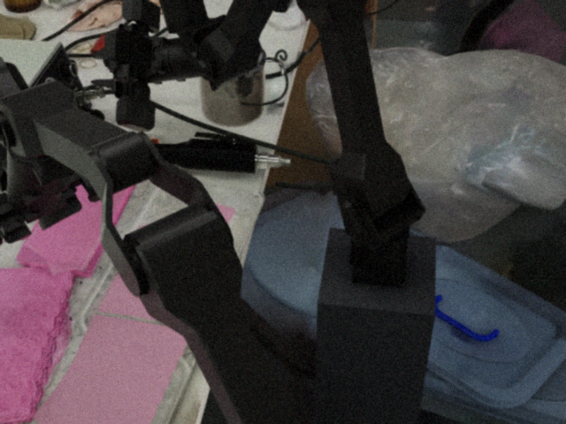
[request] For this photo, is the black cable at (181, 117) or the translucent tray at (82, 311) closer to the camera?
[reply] translucent tray
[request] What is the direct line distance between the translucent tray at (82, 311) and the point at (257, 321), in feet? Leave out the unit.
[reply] 2
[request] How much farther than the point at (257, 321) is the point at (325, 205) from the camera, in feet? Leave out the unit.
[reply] 1
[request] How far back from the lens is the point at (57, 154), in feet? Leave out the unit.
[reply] 2
